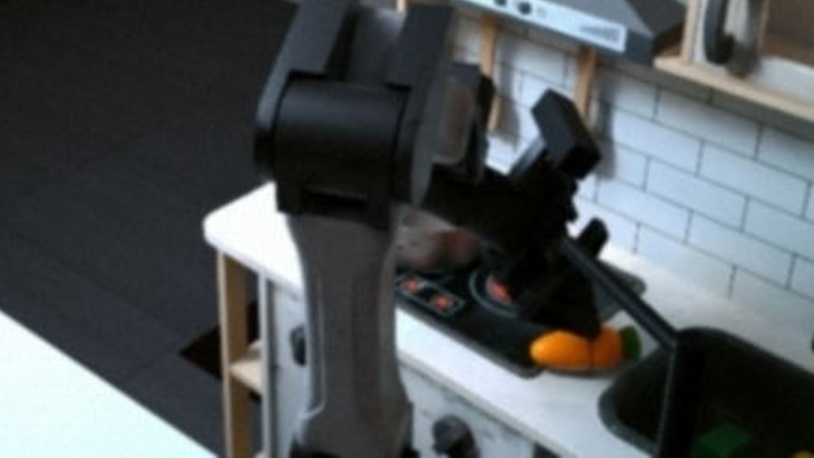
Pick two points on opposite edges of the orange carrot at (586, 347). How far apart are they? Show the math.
True size ≈ 9.2 cm
Opposite edges: (531, 347), (640, 347)
Size in the image = 640 - 531 = 109 px
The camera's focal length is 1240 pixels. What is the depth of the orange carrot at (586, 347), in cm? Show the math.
Distance = focal length × true size / size in the image = 1240 × 9.2 / 109 = 104.7 cm
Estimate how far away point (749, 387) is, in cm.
108.9
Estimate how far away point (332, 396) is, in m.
0.77
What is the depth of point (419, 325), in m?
1.14
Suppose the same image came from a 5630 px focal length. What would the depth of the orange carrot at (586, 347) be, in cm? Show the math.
Distance = focal length × true size / size in the image = 5630 × 9.2 / 109 = 475.2 cm
